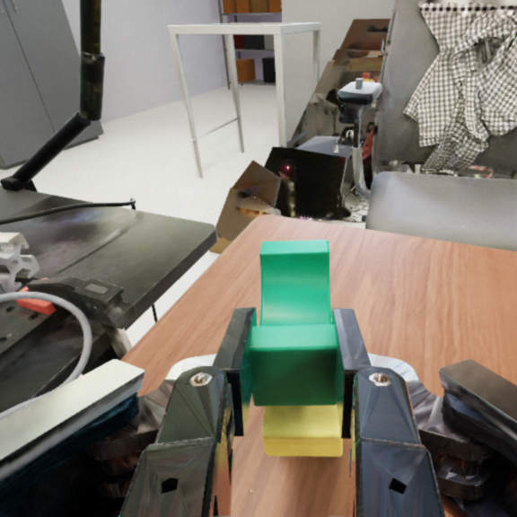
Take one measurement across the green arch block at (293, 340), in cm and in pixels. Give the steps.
Actual size ≈ 6.5 cm
Edges: (292, 240), (294, 405)
Size in the image = √((294 − 292)² + (405 − 240)²) = 165 px
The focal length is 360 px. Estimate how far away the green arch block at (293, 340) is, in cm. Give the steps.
Distance from the camera = focal length × actual size ÷ size in the image = 360 × 6.5 ÷ 165 = 14.2 cm
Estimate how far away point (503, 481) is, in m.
0.073
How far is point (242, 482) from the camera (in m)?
0.155
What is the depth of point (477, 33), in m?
0.969
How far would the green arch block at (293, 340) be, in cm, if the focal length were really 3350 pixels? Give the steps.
Distance from the camera = focal length × actual size ÷ size in the image = 3350 × 6.5 ÷ 165 = 132.0 cm
